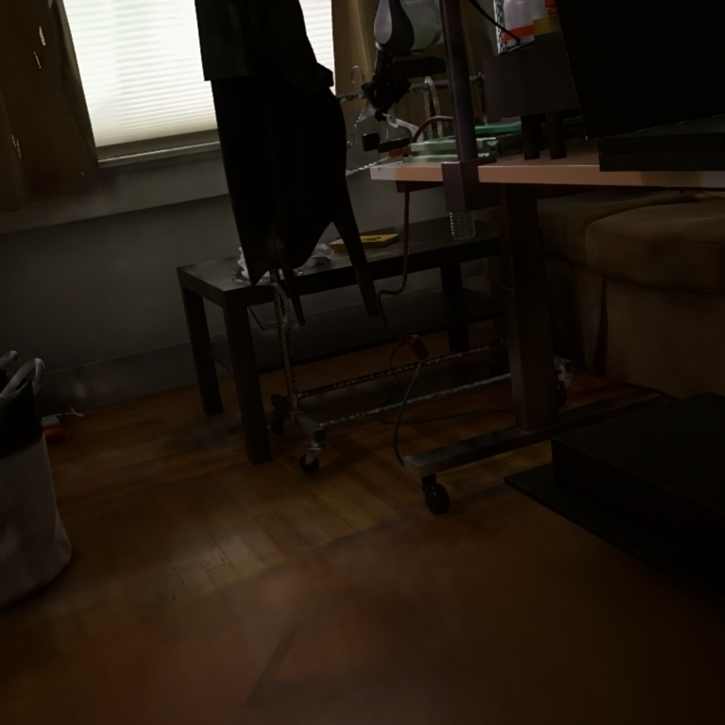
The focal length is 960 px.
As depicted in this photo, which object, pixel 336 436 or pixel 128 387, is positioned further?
pixel 128 387

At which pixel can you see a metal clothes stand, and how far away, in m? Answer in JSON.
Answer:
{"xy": [312, 429], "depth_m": 2.281}

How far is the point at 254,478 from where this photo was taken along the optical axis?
2.352m

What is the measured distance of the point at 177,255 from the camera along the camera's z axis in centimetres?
318.5

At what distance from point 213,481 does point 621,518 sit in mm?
1125

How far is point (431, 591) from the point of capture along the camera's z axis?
1703 millimetres

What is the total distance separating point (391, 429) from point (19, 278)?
1310mm

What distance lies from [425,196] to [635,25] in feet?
7.772

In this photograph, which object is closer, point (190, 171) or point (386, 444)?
point (386, 444)

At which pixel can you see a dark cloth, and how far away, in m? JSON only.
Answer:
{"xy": [255, 78], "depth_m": 2.059}

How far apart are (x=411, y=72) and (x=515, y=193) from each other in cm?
39.7

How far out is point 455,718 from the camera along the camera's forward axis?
1.352 m

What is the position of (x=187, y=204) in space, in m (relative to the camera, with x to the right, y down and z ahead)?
(-0.578, -0.522, 3.165)

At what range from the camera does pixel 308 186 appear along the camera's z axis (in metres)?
2.231

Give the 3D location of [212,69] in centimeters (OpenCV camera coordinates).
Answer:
(-31.0, -60.8, 198.8)

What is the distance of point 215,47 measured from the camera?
1.969 meters

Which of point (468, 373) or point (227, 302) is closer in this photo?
point (227, 302)

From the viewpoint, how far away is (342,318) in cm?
291.7

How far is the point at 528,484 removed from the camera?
1.753m
